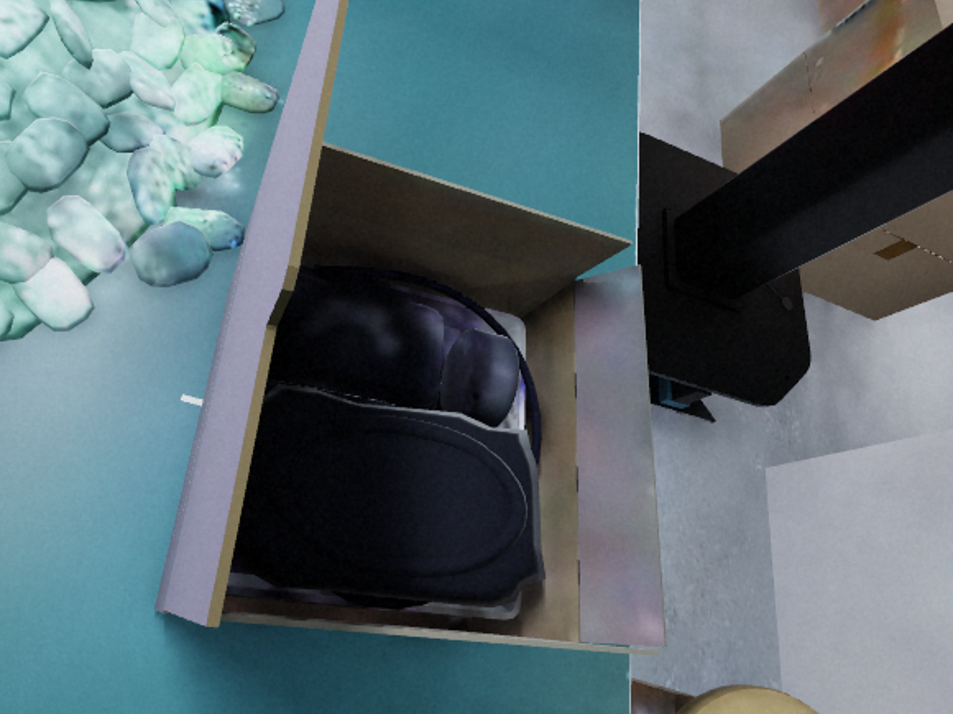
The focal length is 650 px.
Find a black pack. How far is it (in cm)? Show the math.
Location: (329, 494)
Opposite edges: (383, 597), (415, 408)
Size in the image = sqrt((415 - 383)^2 + (597 - 408)^2) = 192 px
Actual size: about 7.8 cm
Depth = focal length * actual size / size in the image = 650 * 7.8 / 192 = 26.4 cm
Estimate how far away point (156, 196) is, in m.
0.387
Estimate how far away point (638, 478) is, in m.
0.285
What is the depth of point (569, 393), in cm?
32.7
